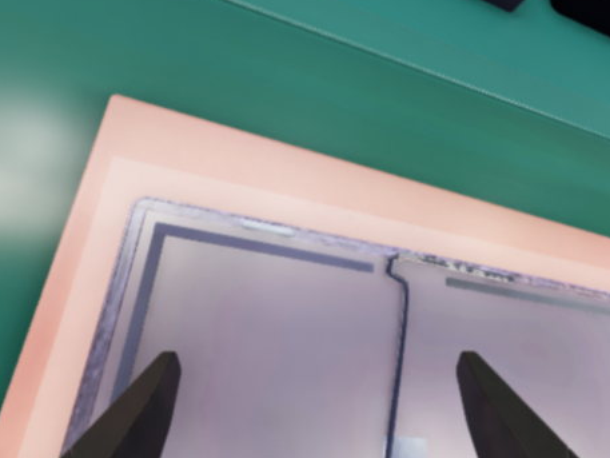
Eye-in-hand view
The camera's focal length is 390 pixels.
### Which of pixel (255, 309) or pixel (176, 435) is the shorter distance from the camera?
Pixel (176, 435), I think.

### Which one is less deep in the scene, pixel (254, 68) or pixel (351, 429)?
That would be pixel (351, 429).

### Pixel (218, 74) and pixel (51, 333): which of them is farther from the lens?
pixel (218, 74)

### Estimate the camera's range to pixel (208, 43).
The camera is 9 inches from pixel (208, 43).

